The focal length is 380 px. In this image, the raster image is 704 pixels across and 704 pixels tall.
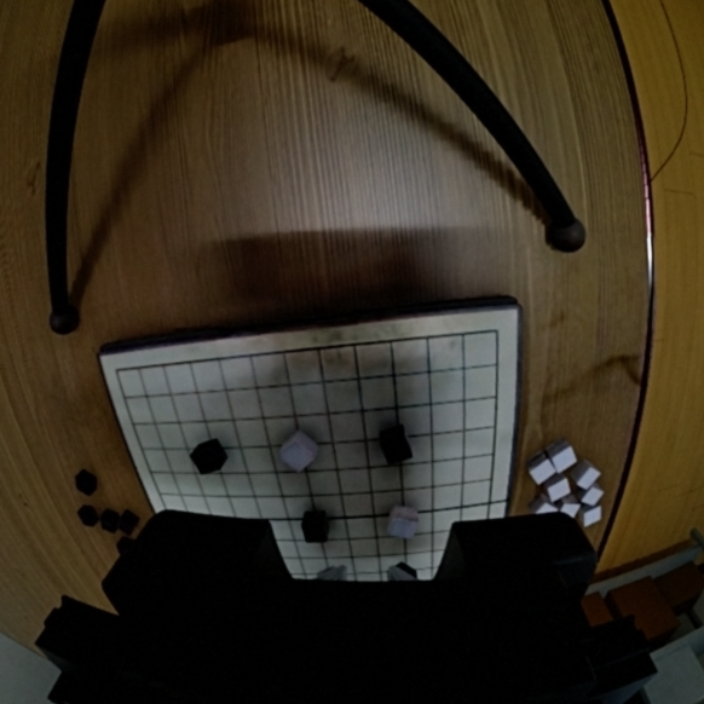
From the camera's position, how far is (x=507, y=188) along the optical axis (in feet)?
0.452

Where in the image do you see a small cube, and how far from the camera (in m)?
(399,517), 0.156 m

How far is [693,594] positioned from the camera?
0.898 meters

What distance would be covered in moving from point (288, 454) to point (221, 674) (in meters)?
0.124

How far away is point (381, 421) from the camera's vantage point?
0.501 feet

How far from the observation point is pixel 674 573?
1.017m

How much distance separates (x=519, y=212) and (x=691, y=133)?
4.212 feet

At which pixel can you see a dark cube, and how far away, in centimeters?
(213, 461), 15.1 centimeters

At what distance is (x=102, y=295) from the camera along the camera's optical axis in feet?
0.521

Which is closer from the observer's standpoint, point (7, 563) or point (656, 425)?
point (7, 563)

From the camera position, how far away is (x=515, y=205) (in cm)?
13.9

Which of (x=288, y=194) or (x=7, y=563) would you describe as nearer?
(x=288, y=194)

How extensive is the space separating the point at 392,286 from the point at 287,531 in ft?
0.422

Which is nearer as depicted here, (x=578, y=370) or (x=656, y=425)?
(x=578, y=370)

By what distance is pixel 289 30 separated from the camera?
4.76 inches

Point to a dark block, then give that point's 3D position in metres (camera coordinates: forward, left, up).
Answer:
(312, 528), at (0.158, 0.018, -0.080)

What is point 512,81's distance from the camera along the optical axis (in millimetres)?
123

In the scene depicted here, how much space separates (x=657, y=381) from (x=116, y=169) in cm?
134.5

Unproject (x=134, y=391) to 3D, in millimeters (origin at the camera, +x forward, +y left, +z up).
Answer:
(155, 101, -18)

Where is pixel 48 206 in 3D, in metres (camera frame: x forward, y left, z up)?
(0.101, 0.112, 0.055)
